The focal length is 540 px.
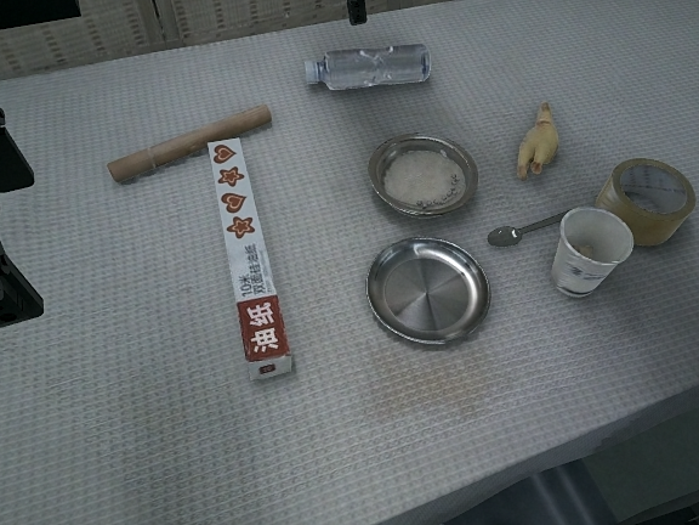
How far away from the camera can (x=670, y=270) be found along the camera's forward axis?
642 millimetres

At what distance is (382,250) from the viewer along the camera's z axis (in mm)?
635

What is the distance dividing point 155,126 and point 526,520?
79.2 centimetres

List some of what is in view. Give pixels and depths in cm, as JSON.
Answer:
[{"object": "steel plate", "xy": [402, 289], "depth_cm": 62.3}, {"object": "clear plastic bottle", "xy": [411, 63], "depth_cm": 78.4}, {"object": "yellow tape roll", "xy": [646, 174], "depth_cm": 68.1}, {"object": "grey spoon", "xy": [494, 240], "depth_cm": 66.0}, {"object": "white paper cup", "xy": [596, 224], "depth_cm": 60.2}, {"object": "brown rolling pin", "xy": [138, 164], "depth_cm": 69.9}]

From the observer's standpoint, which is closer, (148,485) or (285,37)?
(148,485)

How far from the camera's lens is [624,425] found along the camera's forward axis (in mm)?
589

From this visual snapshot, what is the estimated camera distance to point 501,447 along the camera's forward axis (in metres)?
0.53

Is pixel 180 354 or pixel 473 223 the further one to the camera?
pixel 473 223

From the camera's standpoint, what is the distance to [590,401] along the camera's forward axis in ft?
1.81

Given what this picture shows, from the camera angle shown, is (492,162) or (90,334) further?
(492,162)

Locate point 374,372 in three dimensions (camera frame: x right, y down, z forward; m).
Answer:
(0.026, 0.115, 0.568)

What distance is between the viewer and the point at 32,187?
70.3cm

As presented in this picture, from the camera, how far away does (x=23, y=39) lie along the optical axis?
82.1 centimetres

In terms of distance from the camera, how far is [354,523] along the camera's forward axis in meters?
0.49

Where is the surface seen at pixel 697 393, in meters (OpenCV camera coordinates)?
(0.394, 0.148, 0.607)

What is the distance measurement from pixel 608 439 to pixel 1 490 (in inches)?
24.79

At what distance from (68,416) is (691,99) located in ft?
3.06

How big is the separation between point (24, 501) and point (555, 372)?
0.53 metres
